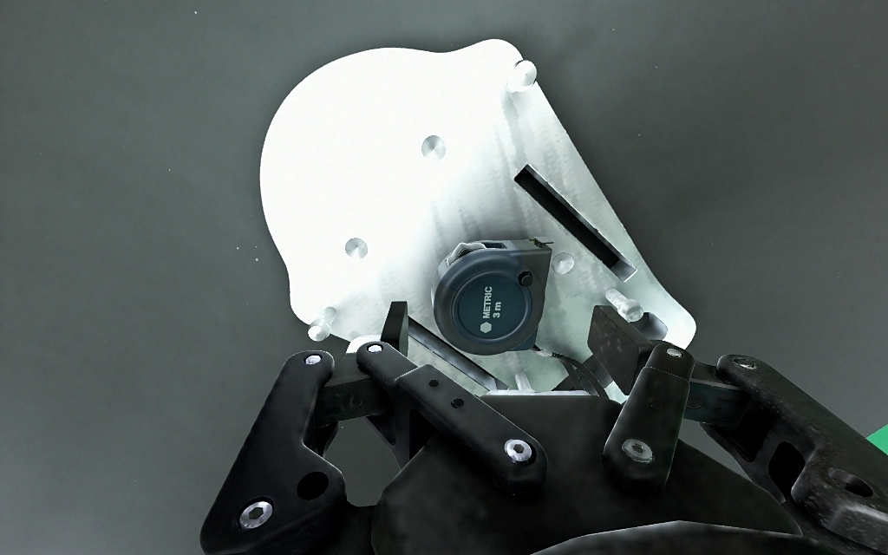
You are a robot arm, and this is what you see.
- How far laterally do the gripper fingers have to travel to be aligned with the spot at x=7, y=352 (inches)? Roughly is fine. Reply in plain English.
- The left/right displacement of the spot at x=7, y=352 relative to the tool tip is 13 inches to the left.
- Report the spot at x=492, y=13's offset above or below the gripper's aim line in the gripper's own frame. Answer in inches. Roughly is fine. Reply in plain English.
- In the gripper's own frame, the vertical correction needed to align with the spot at x=492, y=13 is 5 inches up.
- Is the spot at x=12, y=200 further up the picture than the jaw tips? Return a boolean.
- True.
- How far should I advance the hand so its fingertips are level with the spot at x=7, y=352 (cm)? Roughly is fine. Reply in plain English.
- Counting only the direction the gripper points, the spot at x=7, y=352 is ahead of the jaw tips by 6 centimeters.
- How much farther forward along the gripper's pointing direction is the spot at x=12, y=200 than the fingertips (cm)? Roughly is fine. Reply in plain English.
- Looking down the gripper's axis, the fingertips are behind the spot at x=12, y=200 by 6 centimeters.
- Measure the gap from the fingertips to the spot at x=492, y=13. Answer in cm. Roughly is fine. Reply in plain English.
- Distance from the claw tips to the spot at x=492, y=13 is estimated at 15 centimeters.
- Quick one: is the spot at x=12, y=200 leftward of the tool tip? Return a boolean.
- true
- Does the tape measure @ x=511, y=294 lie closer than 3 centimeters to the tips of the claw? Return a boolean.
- true
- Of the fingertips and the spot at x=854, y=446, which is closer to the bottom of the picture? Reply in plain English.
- The spot at x=854, y=446 is nearer the bottom of the picture than the fingertips.
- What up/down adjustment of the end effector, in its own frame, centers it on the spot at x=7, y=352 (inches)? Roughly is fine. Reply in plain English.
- The up/down move of the end effector in its own frame that lines it up with the spot at x=7, y=352 is 2 inches down.
